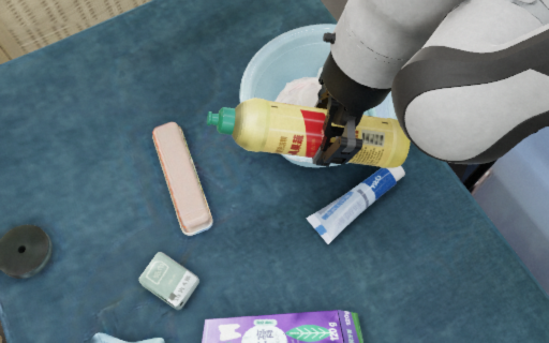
What's the camera depth reading for the yellow bottle located at (273, 132), in inches? Round it. Reply in plain English. The camera is 27 inches from the yellow bottle located at (273, 132).
whats closer to the camera the point at (24, 97) or the point at (76, 283)
Reply in plain English. That would be the point at (76, 283).
Does the point at (283, 125) appear closer to the camera than the point at (151, 119) in this picture? Write 1 for yes and 0 for no. 1
Using depth, how far is the pink case located at (166, 137) from the point at (40, 301), in inches? Round it. Reply in plain English. I get 12 inches.
dist the yellow bottle located at (273, 132) to the point at (76, 283), in inches? Round it. Reply in plain English. Close to 16 inches.
How far does the camera sit from the pink case located at (166, 137), in inches? Round it. Reply in plain English. 38 inches.
the point at (36, 100) further than 20 inches from cam
Write 1 for yes and 0 for no. 1
